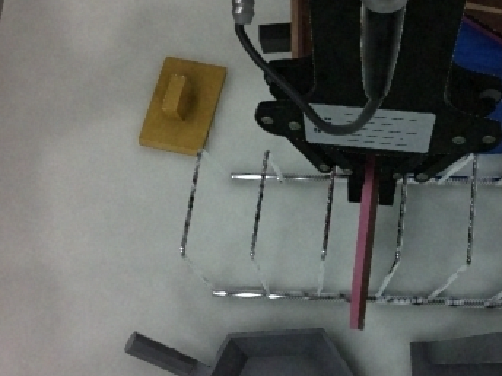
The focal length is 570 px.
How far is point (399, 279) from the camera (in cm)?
37.4
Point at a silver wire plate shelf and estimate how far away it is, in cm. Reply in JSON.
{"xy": [495, 300], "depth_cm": 36.0}
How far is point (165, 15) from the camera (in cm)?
43.5
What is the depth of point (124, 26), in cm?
43.6
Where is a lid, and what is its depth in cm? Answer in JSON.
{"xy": [177, 96], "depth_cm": 39.2}
